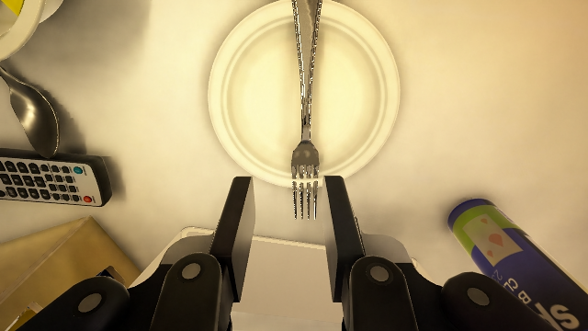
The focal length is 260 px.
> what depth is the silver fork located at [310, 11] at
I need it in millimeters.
~177 millimeters
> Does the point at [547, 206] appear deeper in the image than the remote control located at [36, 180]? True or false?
true
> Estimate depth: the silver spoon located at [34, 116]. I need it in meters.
~0.227 meters
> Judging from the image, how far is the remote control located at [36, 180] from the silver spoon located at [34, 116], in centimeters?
~5.7 centimeters
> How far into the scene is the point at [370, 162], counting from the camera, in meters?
~0.254 meters
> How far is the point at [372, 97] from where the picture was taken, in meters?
~0.217 meters
